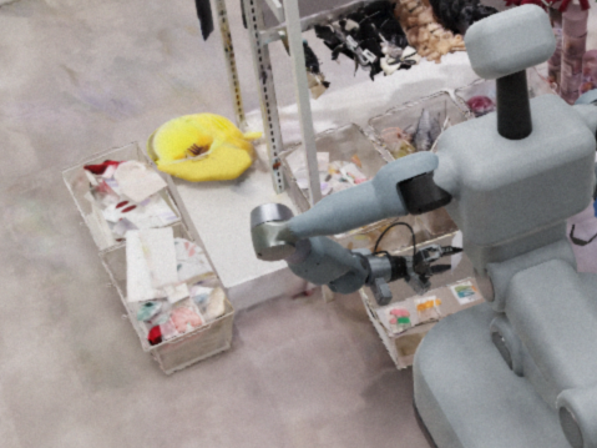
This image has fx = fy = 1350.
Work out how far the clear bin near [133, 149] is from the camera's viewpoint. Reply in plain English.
Somewhere near 3.84 m.

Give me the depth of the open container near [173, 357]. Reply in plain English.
Depth: 3.40 m.

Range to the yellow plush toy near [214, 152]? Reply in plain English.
Close to 3.76 m.

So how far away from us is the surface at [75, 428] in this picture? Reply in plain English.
About 3.36 m.

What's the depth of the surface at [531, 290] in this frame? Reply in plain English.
Approximately 2.90 m.

